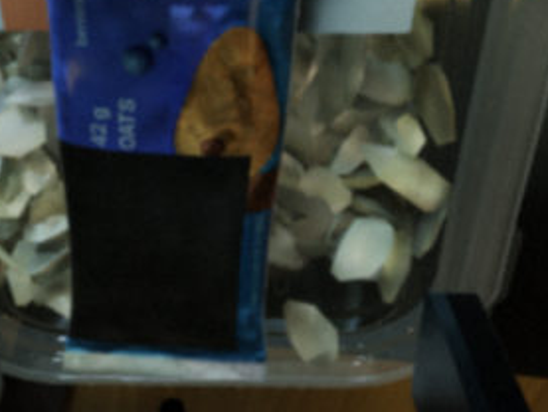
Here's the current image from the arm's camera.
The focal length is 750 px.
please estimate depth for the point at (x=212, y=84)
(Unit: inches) 5.2in
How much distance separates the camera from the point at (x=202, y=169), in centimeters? 14.6cm
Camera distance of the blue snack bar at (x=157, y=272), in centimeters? 16.7cm
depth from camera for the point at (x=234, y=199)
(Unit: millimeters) 152mm
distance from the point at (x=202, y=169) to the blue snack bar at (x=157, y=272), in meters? 0.032m
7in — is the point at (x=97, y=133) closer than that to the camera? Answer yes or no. yes
